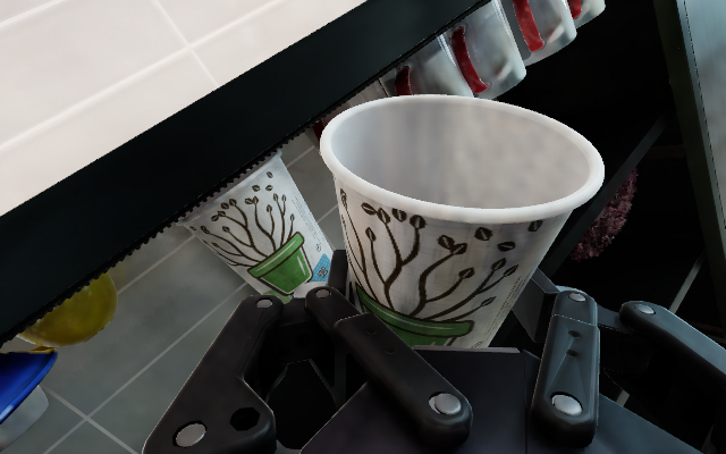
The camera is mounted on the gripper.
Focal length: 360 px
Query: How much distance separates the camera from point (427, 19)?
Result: Maybe 0.280 m.
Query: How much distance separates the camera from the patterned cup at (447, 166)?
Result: Maybe 0.168 m.
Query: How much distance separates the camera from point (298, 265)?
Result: Maybe 0.257 m.
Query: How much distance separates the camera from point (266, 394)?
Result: Maybe 0.109 m.
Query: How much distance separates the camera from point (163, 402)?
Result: Maybe 0.512 m.
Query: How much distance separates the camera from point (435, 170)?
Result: Maybe 0.170 m.
